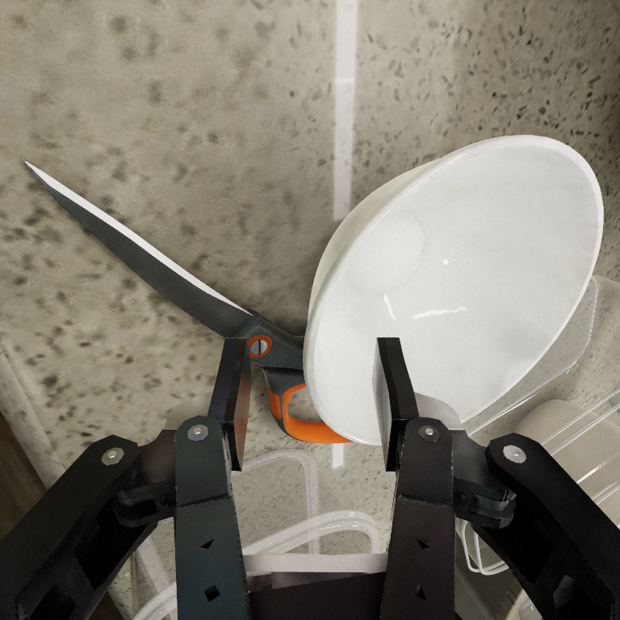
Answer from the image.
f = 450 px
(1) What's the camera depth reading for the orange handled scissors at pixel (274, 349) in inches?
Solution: 7.6 inches
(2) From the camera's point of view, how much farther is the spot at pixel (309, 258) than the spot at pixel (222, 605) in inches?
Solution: 4.8 inches
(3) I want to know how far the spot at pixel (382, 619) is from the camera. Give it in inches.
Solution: 2.8 inches
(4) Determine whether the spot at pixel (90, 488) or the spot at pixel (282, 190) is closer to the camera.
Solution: the spot at pixel (90, 488)
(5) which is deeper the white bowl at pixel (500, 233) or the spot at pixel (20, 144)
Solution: the white bowl at pixel (500, 233)
